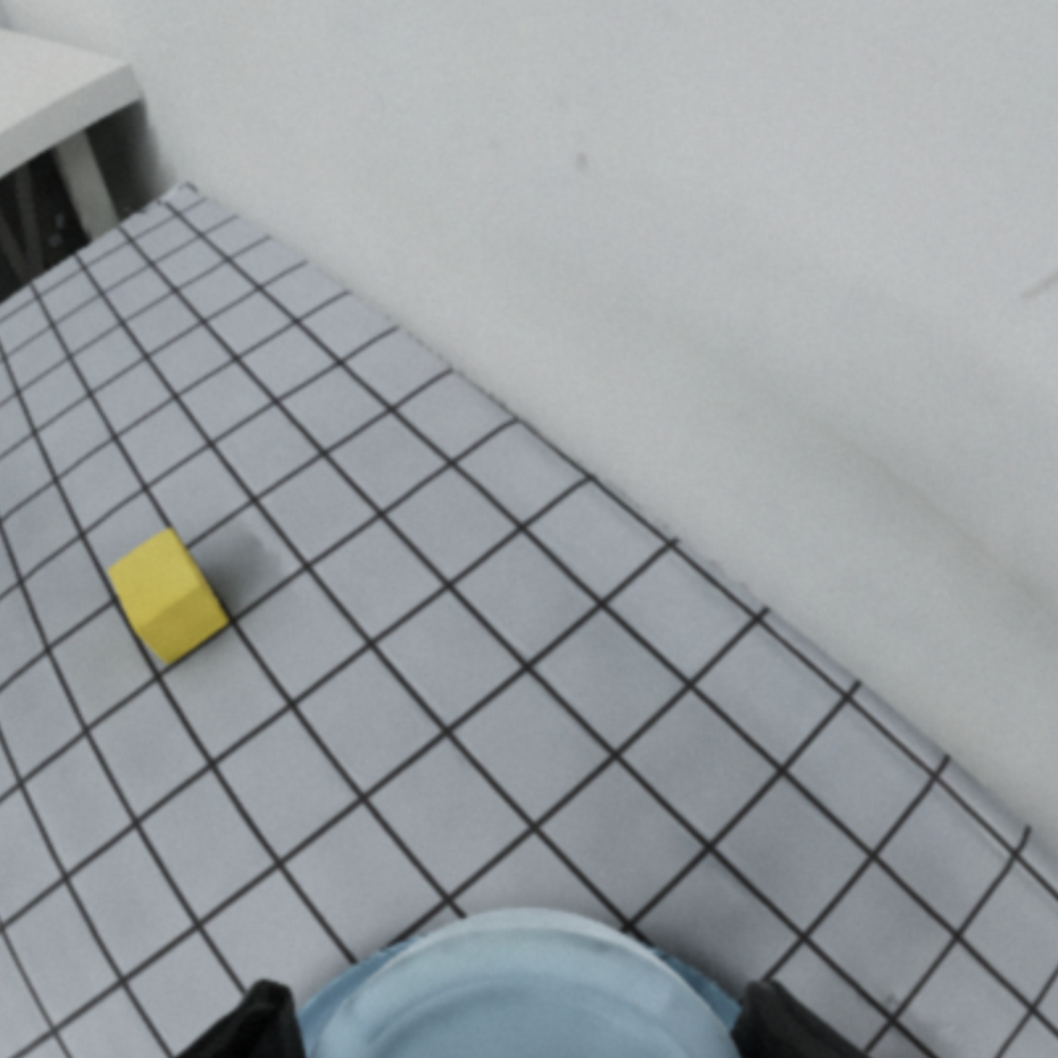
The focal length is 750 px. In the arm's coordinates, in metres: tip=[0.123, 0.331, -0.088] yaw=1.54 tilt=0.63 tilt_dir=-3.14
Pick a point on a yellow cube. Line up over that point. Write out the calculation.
Yellow cube: pixel (167, 627)
Spot straight below the gripper: (526, 1039)
Error right in the picture ≈ -0.141 m
Error up in the picture ≈ 0.128 m
Picture right, in the arm's axes = (cos(yaw), sin(yaw)) = (cos(1.54), sin(1.54)) = (0.031, 1.000)
Picture up, in the arm's axes = (-sin(yaw), cos(yaw)) = (-1.000, 0.031)
Move = error right × picture right + error up × picture up = -0.141 × (0.031, 1.000) + 0.128 × (-1.000, 0.031) = (-0.132, -0.137) m
Target = tip + move = (0.123, 0.331) + (-0.132, -0.137) = (-0.009, 0.194) m
Distance to move = √((-0.132)² + (-0.137)²) = 0.190 m
Lined up already (within 0.02 m)? 0.190 ≥ 0.02, so no
